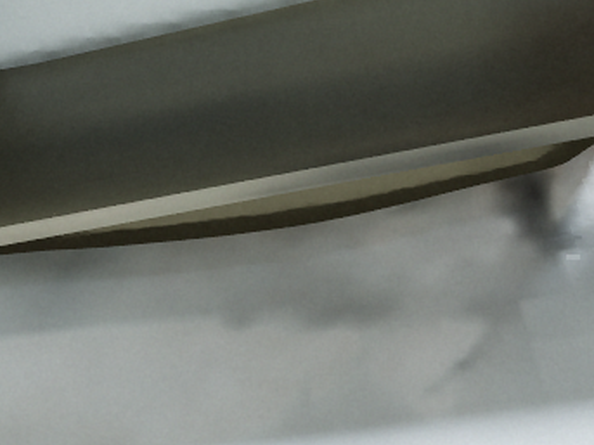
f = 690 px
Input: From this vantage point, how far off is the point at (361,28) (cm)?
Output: About 66.3 cm.
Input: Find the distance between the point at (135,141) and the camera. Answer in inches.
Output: About 23.2 in.
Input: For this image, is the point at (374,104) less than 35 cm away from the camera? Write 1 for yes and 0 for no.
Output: 0
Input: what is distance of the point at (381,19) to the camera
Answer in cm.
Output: About 66.7 cm.
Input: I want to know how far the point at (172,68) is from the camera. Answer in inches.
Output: About 27.6 in.
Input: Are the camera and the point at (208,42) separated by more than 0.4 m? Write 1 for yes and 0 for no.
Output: 1
